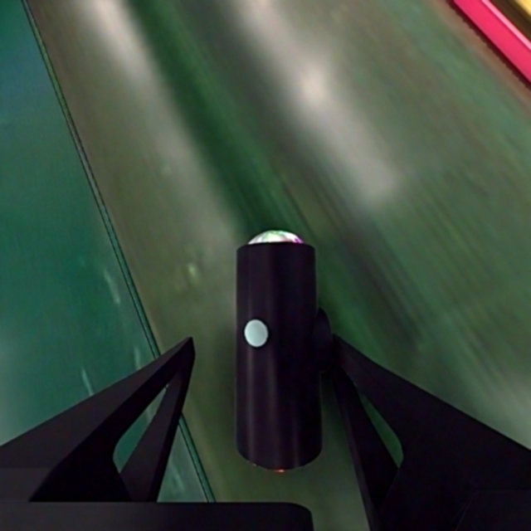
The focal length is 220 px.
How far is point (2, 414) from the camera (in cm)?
16.3
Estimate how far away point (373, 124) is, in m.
0.147
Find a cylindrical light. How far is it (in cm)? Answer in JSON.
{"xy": [298, 345], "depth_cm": 9.8}
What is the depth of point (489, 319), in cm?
12.2
